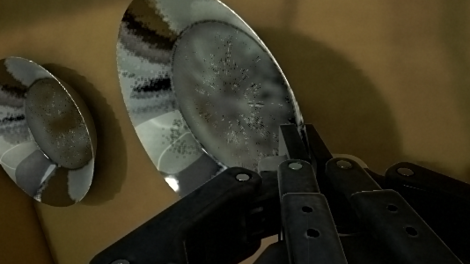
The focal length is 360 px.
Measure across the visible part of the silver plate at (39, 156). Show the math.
Real size ≈ 13.1 cm
Edge pixels: (4, 58), (77, 202)
Apparent size = √((77 − 4)² + (202 − 58)²) = 161 px
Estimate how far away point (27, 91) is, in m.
0.33
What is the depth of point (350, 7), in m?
0.19
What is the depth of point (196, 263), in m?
0.10
